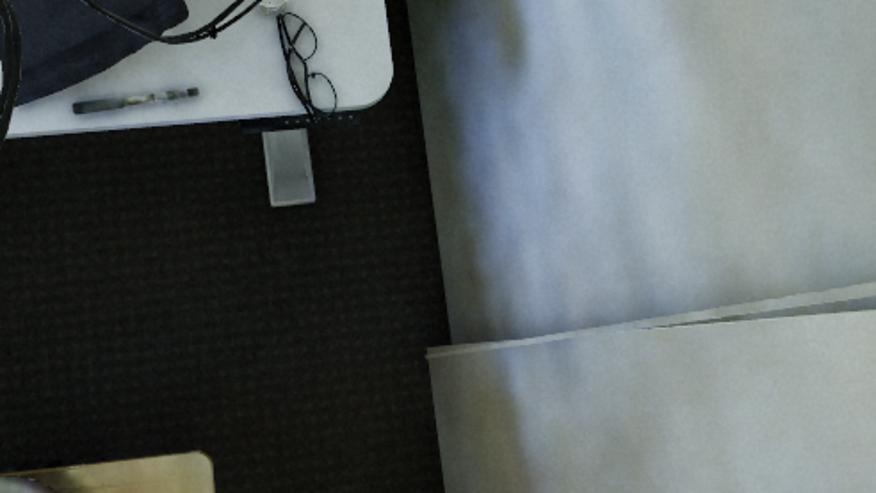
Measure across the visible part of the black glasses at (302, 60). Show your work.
True size ≈ 13.8 cm
Edges: (286, 12), (323, 119)
Size in the image = √((323 − 286)² + (119 − 12)²) = 113 px
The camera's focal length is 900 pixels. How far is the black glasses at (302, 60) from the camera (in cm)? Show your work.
Depth = focal length × true size ÷ size in the image = 900 × 13.8 ÷ 113 = 109.9 cm
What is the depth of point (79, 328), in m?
1.712
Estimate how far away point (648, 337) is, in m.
0.768
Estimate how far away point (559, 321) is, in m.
1.135
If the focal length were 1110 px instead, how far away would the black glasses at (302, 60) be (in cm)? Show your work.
Depth = focal length × true size ÷ size in the image = 1110 × 13.8 ÷ 113 = 135.6 cm
